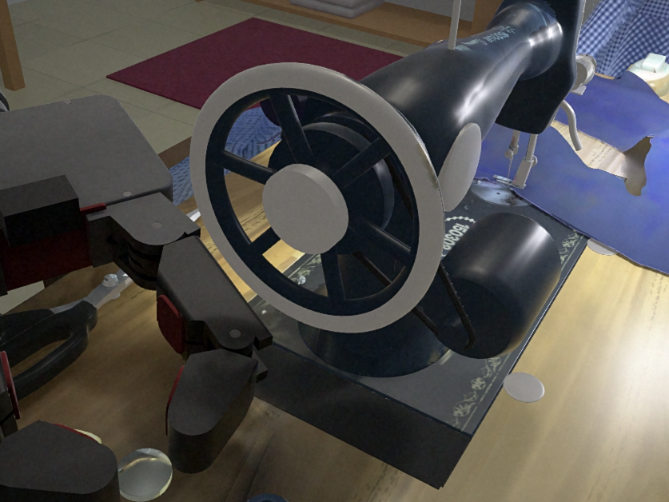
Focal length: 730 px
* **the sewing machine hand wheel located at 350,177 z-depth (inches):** 13.0
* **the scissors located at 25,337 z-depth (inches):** 17.9
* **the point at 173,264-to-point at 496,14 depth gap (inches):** 5.4
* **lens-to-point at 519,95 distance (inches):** 23.3
